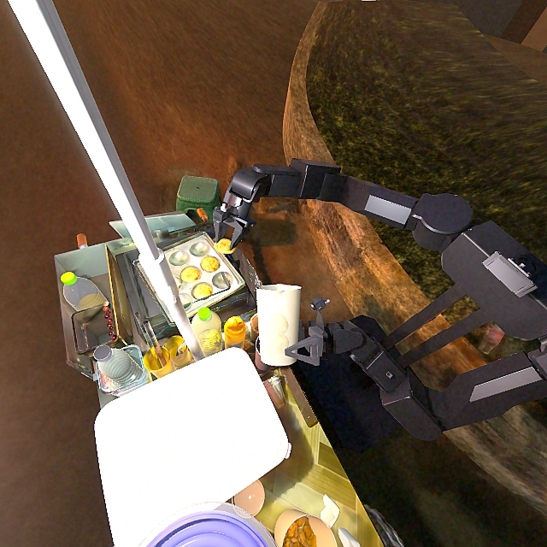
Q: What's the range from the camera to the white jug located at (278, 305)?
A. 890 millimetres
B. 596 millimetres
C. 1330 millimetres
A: B. 596 millimetres
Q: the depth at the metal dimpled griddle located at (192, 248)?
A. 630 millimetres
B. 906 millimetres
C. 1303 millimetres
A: B. 906 millimetres
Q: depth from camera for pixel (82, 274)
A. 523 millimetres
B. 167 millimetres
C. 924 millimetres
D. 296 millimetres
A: C. 924 millimetres
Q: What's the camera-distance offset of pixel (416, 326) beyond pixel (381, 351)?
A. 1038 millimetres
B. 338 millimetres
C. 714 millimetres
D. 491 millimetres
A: B. 338 millimetres
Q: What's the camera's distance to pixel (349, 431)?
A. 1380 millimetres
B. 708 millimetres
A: A. 1380 millimetres
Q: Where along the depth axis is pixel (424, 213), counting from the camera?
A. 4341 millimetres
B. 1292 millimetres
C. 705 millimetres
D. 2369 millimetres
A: C. 705 millimetres
